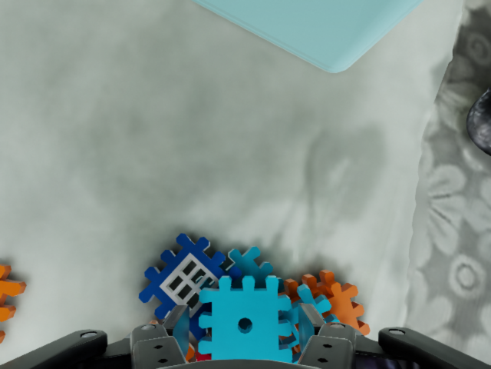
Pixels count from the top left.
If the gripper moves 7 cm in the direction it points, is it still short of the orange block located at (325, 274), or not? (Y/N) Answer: N
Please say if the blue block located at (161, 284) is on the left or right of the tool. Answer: Left
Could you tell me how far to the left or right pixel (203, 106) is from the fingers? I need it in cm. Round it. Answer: Left 3 cm
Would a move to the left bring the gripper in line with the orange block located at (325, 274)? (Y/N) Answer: N
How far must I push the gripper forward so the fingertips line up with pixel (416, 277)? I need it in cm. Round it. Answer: 6 cm
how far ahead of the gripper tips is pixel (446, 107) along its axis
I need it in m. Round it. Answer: 0.08 m
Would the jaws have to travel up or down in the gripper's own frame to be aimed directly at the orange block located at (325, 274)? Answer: Up
